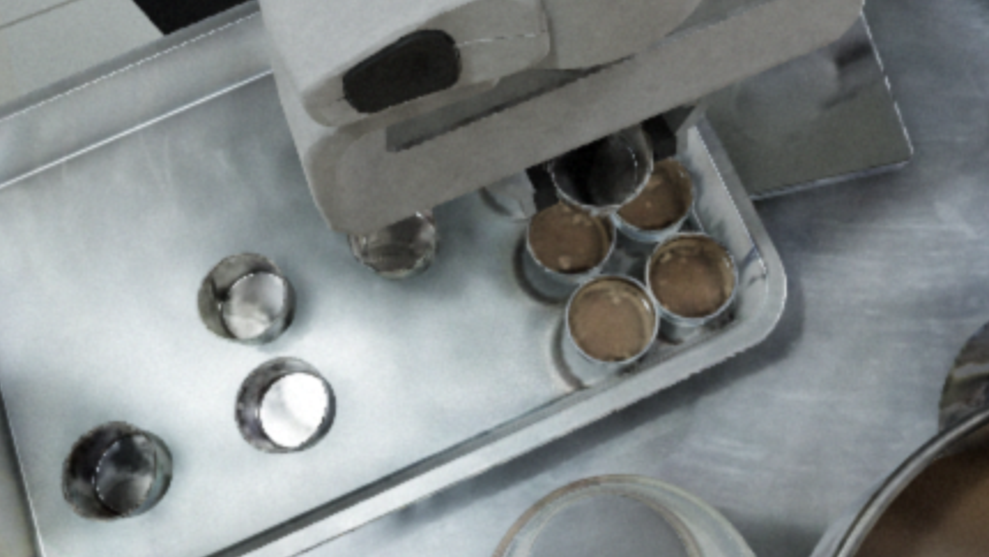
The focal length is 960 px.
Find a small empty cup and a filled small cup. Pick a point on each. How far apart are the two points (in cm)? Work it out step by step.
Small empty cup: pixel (244, 302), depth ≈ 46.8 cm
Filled small cup: pixel (693, 288), depth ≈ 44.8 cm
Gap in the image plane ≈ 21.7 cm
Depth gap = 46.8 − 44.8 = 2.0 cm
Straight-line distance = √(gap in the image plane² + depth gap²) = √(21.7² + 2.0²) = 21.8 cm
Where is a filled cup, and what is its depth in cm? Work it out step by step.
Pixel: (610, 304)
Edges: (611, 273), (611, 368)
Size in pixels = 368 − 273 = 95 px
Physical size ≈ 4.5 cm
Distance from the camera = focal length × physical size ÷ size in pixels = 960 × 4.5 ÷ 95 = 45.5 cm
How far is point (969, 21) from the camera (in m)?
0.508
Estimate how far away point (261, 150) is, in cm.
49.6
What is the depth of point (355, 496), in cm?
43.6
